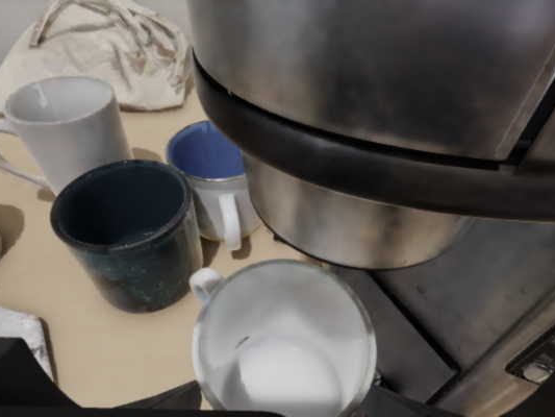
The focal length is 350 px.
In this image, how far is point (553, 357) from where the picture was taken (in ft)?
0.436

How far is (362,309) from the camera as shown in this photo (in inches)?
6.17

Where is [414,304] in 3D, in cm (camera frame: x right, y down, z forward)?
(7.6, 5.4, 19.7)

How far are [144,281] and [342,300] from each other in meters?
0.167

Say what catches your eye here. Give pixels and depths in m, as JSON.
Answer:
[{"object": "tall white mug", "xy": [91, 136], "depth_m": 0.309}, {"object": "dark mug", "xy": [107, 237], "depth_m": 0.336}]

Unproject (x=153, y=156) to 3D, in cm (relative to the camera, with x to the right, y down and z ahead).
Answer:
(-16.2, -6.7, 46.2)

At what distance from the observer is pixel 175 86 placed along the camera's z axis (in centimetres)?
54.8

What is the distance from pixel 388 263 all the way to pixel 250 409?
15.7 centimetres

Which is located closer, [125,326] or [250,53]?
[250,53]

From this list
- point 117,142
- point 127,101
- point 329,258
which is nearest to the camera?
point 329,258

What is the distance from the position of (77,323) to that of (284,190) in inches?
11.69

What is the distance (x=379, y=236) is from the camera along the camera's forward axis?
0.077 metres

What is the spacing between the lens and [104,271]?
0.256 m

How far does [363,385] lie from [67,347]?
10.05 inches

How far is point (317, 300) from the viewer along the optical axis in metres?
0.188

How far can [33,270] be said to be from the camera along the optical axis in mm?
335

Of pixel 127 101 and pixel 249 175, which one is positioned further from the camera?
pixel 127 101

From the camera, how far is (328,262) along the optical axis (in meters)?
0.091
